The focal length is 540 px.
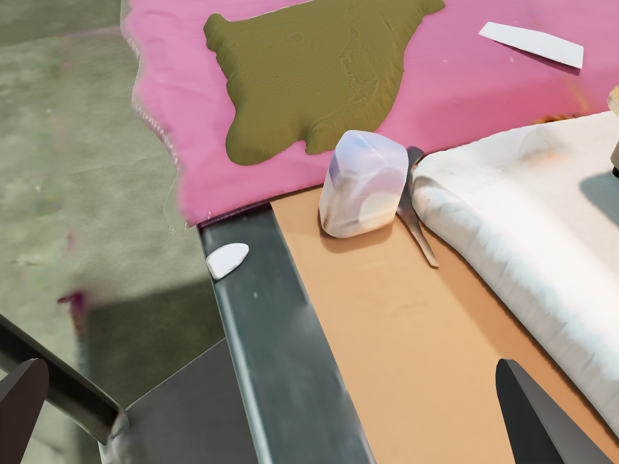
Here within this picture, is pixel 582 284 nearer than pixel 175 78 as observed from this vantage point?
Yes

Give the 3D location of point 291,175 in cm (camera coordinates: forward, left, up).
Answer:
(41.6, 1.4, 4.4)

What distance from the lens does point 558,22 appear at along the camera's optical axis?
593 millimetres

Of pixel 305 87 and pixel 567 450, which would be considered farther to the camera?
pixel 305 87

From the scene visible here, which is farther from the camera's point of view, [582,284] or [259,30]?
[259,30]

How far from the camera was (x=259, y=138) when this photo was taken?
1.414 feet

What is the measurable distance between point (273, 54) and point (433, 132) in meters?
0.18

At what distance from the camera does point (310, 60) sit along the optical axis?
1.690 ft

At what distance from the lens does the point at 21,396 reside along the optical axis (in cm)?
8.2

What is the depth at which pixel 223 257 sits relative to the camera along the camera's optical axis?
1.173 ft

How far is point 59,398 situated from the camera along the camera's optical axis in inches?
21.48

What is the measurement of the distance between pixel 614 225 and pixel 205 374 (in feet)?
1.64

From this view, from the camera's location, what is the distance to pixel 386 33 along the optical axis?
0.55 meters

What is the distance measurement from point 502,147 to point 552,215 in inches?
3.20

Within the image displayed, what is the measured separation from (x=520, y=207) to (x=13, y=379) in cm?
33.0

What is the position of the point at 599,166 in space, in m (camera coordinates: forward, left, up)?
(0.384, -0.206, 0.047)

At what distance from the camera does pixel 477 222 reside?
34.8 centimetres

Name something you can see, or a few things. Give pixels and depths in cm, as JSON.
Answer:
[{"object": "thin dark strip", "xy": [410, 214], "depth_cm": 38.5}, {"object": "translucent plastic case", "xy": [337, 212], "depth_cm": 36.4}, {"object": "green fabric garment", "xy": [324, 88], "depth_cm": 48.0}]
